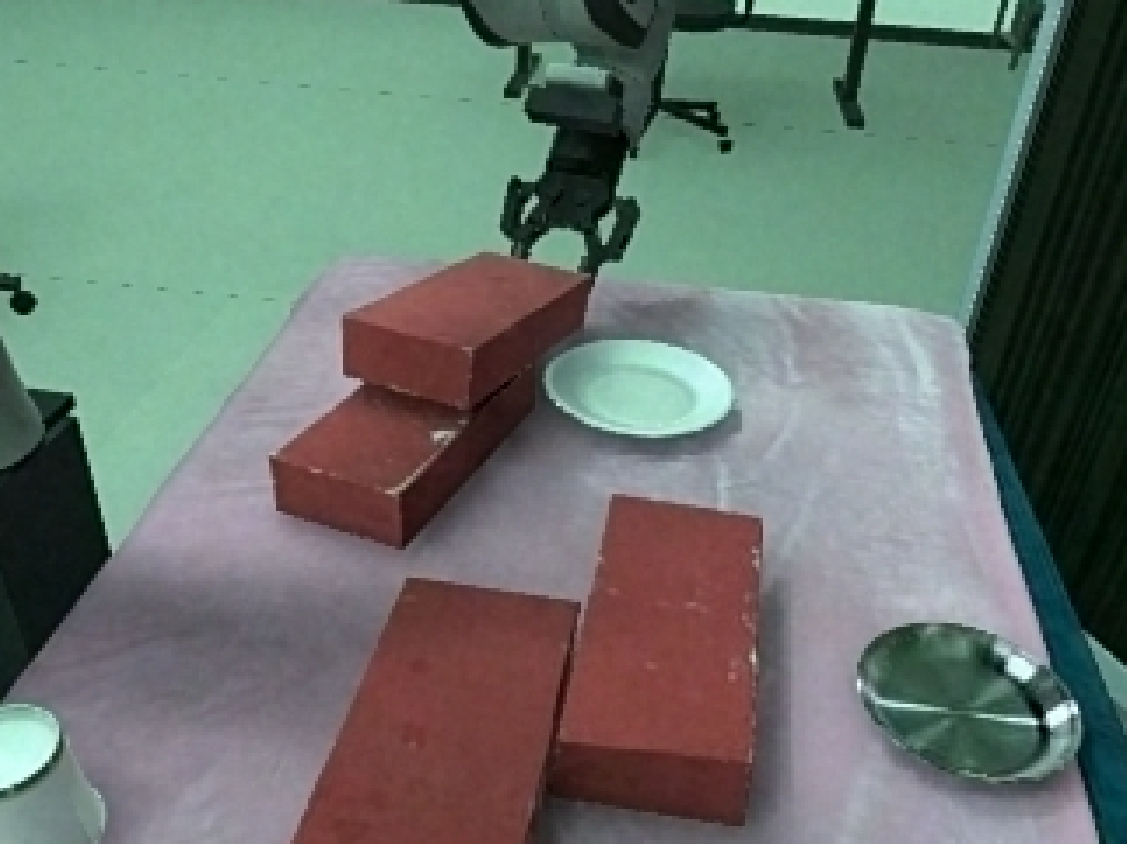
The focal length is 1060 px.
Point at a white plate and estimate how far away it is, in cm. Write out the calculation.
Pixel: (659, 386)
Edge pixels: (546, 388), (730, 388)
Span in pixels = 730 - 546 = 184 px
Real span: about 17.3 cm
Distance from the camera = focal length * real span / span in pixels = 1060 * 17.3 / 184 = 99.7 cm
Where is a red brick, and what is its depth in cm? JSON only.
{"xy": [477, 337], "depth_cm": 83.3}
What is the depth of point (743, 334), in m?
1.13
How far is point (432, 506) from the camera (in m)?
0.82
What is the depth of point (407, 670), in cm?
62.5
